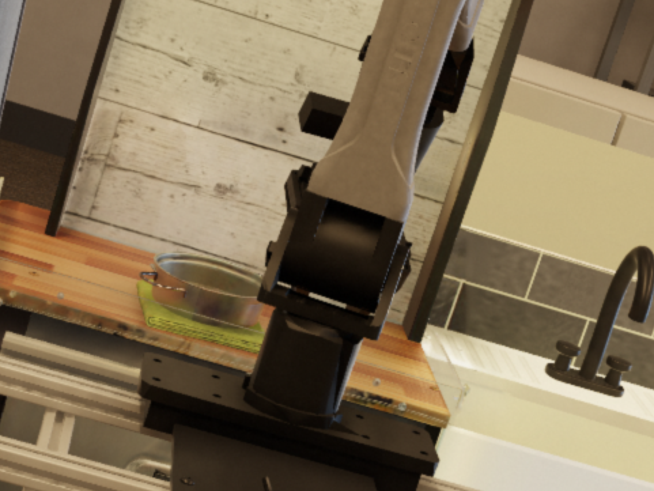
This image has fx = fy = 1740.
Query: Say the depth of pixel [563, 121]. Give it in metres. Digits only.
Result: 2.206
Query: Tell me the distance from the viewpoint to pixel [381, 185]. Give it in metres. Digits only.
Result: 1.099
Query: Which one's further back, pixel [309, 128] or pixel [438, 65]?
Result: pixel [309, 128]
